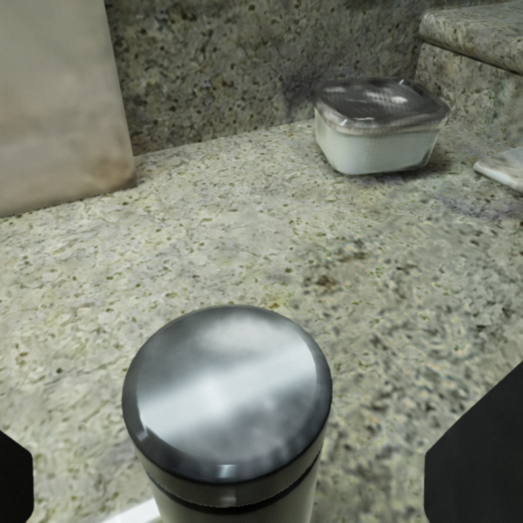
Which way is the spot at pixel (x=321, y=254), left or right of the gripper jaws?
Right.
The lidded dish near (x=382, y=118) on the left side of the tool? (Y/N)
N.
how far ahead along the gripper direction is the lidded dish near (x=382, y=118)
37.4 centimeters.
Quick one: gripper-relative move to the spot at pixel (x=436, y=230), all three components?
Right: 17.1 centimeters, then up: 5.2 centimeters, then forward: 34.0 centimeters.
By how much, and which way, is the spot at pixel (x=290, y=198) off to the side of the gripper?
Right: 3.6 centimeters.
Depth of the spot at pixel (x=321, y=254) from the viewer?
39.4 centimeters.
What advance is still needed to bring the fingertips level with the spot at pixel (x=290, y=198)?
38.5 centimeters.
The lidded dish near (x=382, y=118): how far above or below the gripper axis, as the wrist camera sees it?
Up: 16.3 centimeters.
